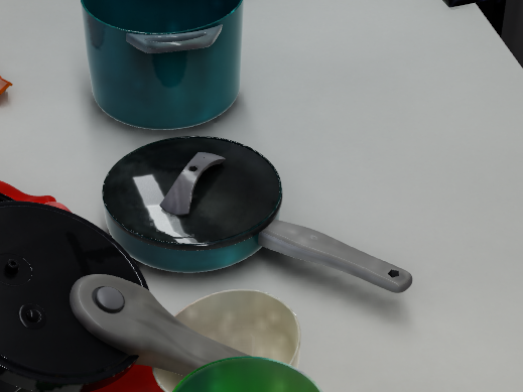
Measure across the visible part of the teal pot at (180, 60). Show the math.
Physical span ≈ 10.8 cm
Edge pixels: (84, 37), (241, 37)
Apparent span = 241 − 84 = 157 px
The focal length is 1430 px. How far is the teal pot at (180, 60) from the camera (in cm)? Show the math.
Depth = focal length × physical span / apparent span = 1430 × 10.8 / 157 = 98.4 cm
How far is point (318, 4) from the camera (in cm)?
112.7
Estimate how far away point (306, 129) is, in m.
0.995
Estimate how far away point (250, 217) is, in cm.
87.2
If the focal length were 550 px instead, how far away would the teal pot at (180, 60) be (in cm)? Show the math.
Depth = focal length × physical span / apparent span = 550 × 10.8 / 157 = 37.8 cm
